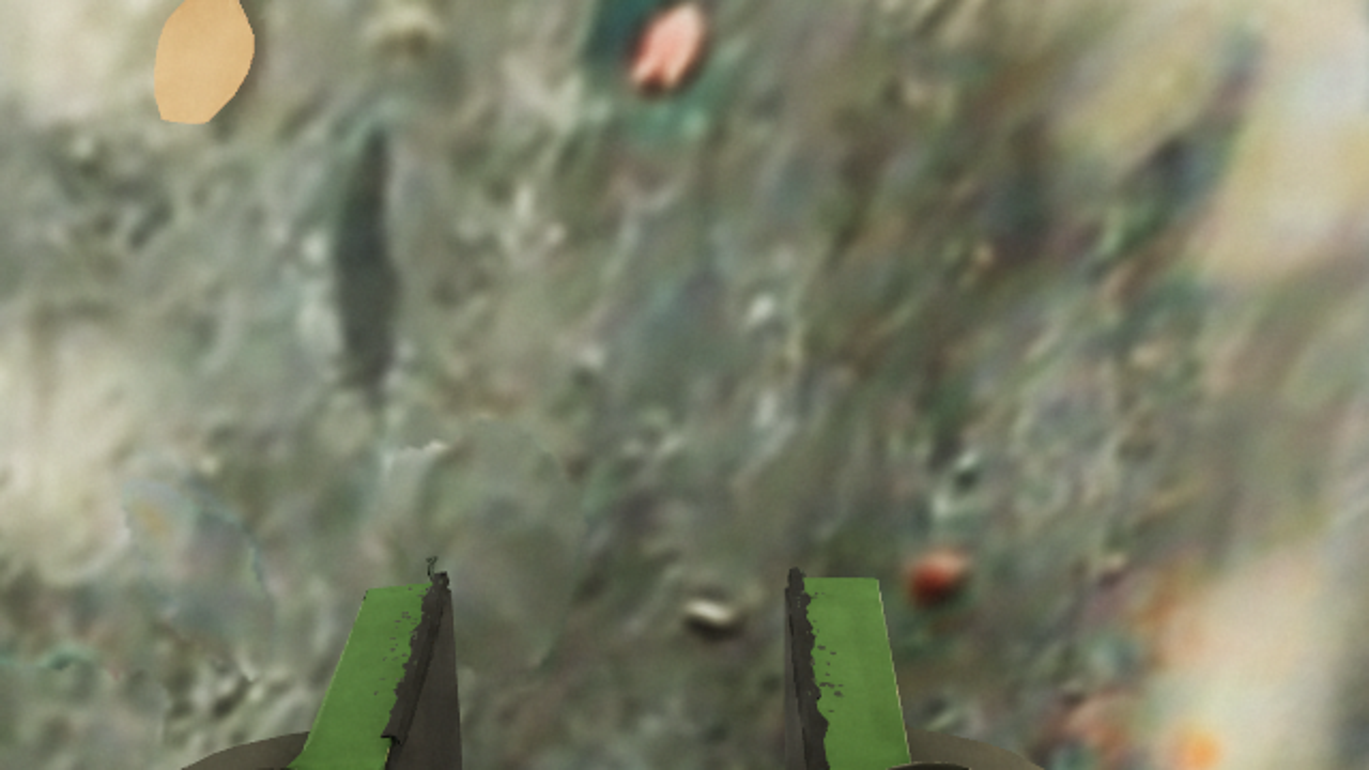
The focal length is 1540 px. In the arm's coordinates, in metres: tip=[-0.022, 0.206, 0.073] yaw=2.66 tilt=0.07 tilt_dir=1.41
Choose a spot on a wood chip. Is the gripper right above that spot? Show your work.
Wood chip: pixel (195, 67)
Spot straight below the gripper: (631, 415)
Offset right in the picture: about -0.053 m
Offset up in the picture: about 0.049 m
Picture right, in the arm's axes = (cos(yaw), sin(yaw)) = (cos(2.66), sin(2.66)) = (-0.886, 0.463)
Picture up, in the arm's axes = (-sin(yaw), cos(yaw)) = (-0.463, -0.886)
Move = offset right * picture right + offset up * picture up = -0.053 * (-0.886, 0.463) + 0.049 * (-0.463, -0.886) = (0.024, -0.068) m
Goal = tip + move = (-0.022, 0.206) + (0.024, -0.068) = (0.002, 0.138) m
Length of the move = sqrt(0.024^2 + (-0.068)^2) = 0.072 m
Lined up (within 0.02 m)? 0.072 >= 0.02, so no
